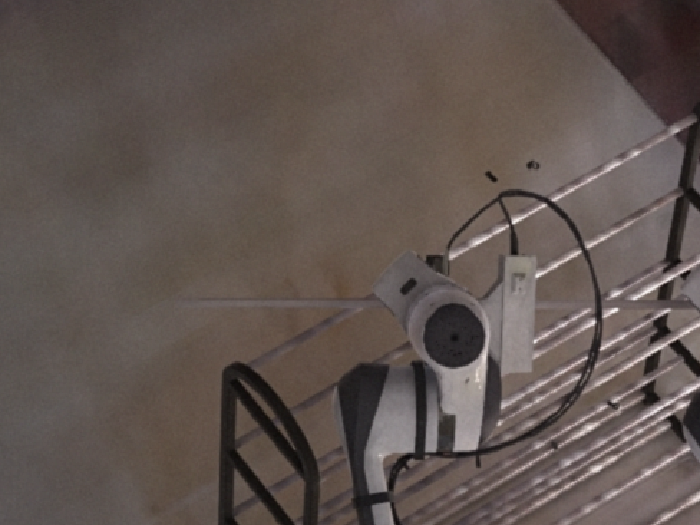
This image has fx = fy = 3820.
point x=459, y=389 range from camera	4.2 m
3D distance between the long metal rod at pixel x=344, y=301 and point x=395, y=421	0.3 m
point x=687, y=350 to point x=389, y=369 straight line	1.0 m
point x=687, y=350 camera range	5.2 m
